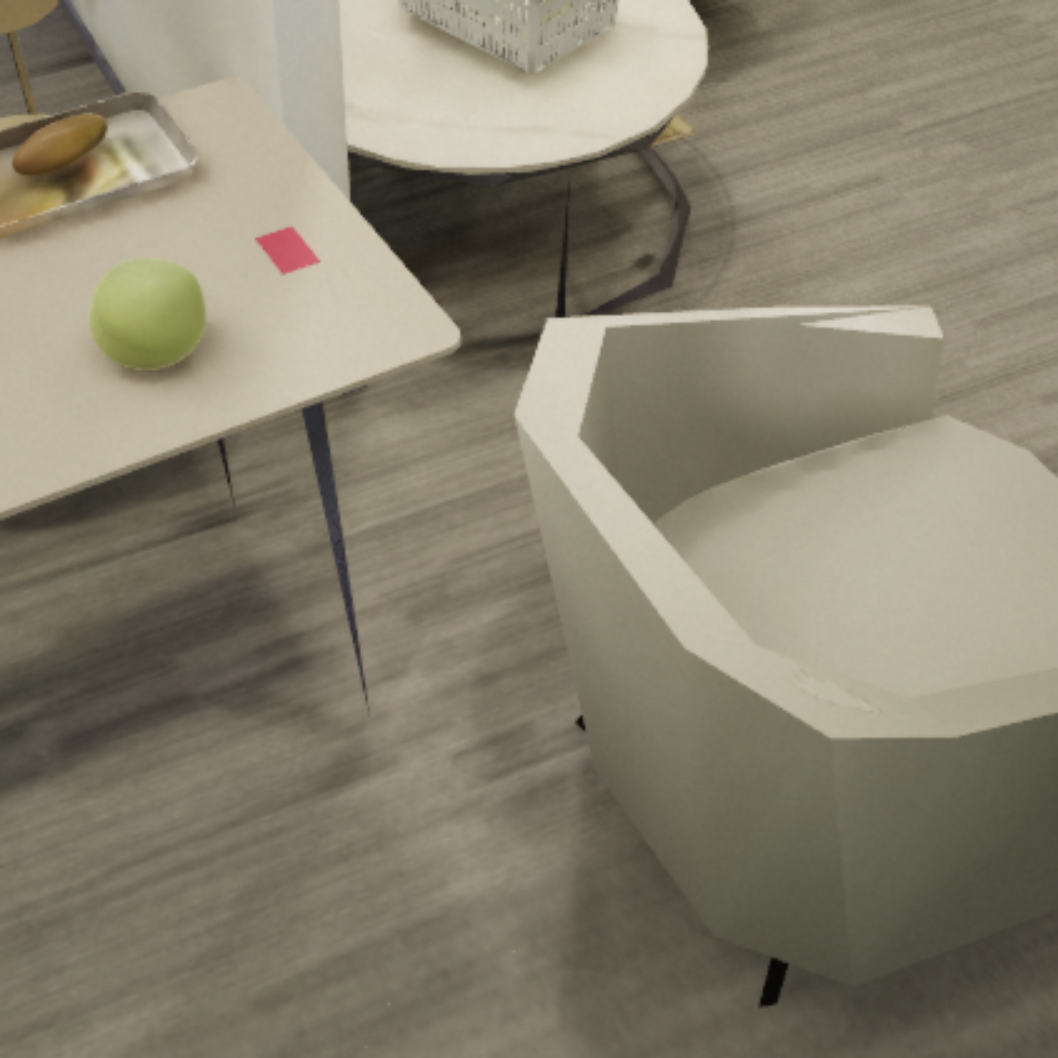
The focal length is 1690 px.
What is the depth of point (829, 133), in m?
3.434
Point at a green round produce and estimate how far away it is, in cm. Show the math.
Pixel: (143, 296)
Edge pixels: (90, 313), (206, 313)
Size in the image = 206 - 90 = 116 px
Physical size ≈ 12.7 cm
Distance from the camera = focal length × physical size / size in the image = 1690 × 12.7 / 116 = 185.0 cm
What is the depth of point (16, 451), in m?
1.794
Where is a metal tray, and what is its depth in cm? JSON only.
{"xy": [158, 153], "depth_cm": 217.1}
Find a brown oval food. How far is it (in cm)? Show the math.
Pixel: (71, 141)
Edge pixels: (12, 168), (104, 121)
Size in the image = √((104 - 12)² + (168 - 121)²) = 103 px
Physical size ≈ 13.6 cm
Distance from the camera = focal length × physical size / size in the image = 1690 × 13.6 / 103 = 223.1 cm
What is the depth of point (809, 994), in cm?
211.3
